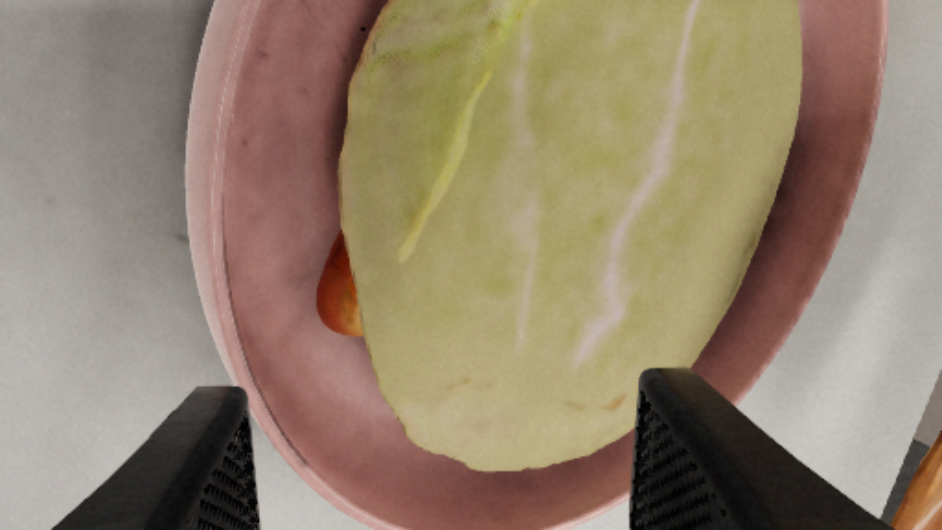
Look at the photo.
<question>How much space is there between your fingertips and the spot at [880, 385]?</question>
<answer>About 37.1 cm</answer>
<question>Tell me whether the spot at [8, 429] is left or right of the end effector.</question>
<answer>Left</answer>
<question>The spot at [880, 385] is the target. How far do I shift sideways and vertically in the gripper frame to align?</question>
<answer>Right: 18.9 cm, down: 16.2 cm</answer>
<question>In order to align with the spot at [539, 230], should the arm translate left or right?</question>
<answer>Right</answer>
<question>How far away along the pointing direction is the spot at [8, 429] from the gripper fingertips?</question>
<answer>About 9.3 cm</answer>
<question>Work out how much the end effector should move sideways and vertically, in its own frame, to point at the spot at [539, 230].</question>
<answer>Right: 2.8 cm, down: 3.2 cm</answer>
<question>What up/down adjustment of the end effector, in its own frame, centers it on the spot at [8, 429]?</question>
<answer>Down: 5.4 cm</answer>
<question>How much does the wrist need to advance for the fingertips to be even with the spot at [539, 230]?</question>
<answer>About 14.0 cm</answer>
